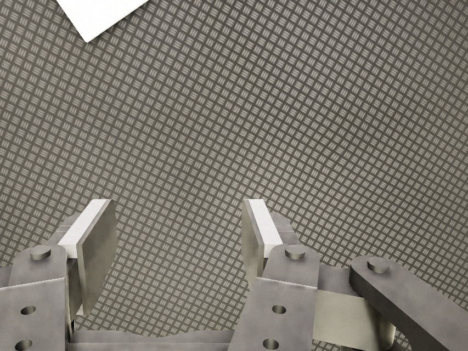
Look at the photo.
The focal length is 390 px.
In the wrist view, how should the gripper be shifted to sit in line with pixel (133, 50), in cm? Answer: 5.5 centimeters left, 6.1 centimeters up
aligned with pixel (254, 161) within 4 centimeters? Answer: no
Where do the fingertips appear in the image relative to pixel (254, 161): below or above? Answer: below
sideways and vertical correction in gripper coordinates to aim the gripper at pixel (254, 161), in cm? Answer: 6.2 centimeters right, 4.6 centimeters down
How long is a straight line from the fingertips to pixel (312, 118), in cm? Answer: 28.9 centimeters
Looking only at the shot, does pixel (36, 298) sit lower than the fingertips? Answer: yes
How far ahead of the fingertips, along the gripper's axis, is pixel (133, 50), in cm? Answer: 25.5 centimeters
